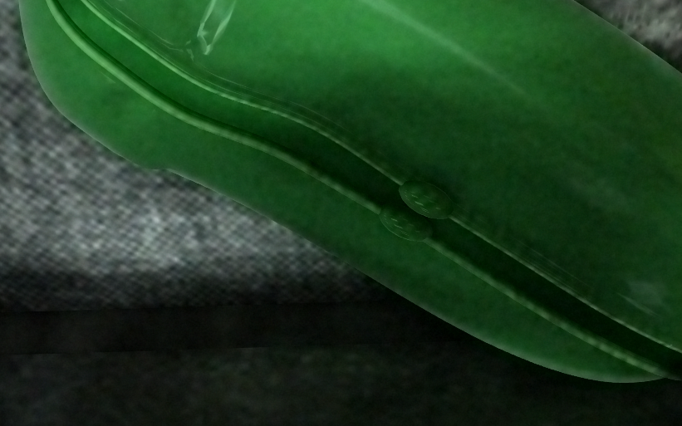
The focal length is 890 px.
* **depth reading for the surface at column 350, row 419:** 11.1 cm
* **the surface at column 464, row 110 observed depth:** 8.0 cm
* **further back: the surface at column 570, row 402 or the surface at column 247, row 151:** The surface at column 570, row 402
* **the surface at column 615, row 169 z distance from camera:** 8.4 cm
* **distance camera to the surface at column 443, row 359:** 11.7 cm
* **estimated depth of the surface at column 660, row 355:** 9.3 cm
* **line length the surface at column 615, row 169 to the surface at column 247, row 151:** 3.5 cm
